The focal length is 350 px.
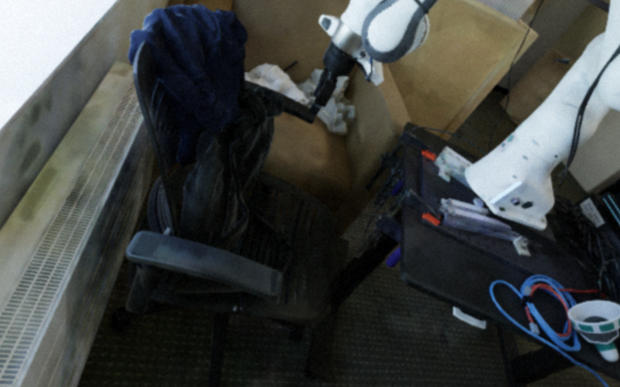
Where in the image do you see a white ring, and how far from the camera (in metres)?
[599,330], 0.648 metres

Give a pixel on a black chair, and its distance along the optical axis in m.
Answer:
(145,270), 0.523 m

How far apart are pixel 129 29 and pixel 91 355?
2.988ft

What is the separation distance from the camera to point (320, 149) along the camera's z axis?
4.340 feet

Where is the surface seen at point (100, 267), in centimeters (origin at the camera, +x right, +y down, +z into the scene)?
(-44.7, 15.9, 74.4)

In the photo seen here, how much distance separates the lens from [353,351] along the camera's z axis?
1.244 metres

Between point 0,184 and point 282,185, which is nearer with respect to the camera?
point 0,184

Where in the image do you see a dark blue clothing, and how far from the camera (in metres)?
[205,87], 0.611 metres

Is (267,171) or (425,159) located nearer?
(425,159)

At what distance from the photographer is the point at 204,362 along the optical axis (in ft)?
3.399

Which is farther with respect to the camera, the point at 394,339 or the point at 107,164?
the point at 394,339

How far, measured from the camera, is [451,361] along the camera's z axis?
1.379 meters

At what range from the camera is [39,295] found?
504mm

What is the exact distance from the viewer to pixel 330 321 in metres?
1.196

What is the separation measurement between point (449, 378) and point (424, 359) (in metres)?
0.116

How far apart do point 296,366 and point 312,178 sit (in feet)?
2.082

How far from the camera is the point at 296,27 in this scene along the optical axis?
1.368 metres

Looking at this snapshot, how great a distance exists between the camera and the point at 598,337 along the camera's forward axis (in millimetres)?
693

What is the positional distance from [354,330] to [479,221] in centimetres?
73.4

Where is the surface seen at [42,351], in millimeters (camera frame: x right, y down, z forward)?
(-372, 220, 484)

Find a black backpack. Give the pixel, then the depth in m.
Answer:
(238, 161), 0.782 m
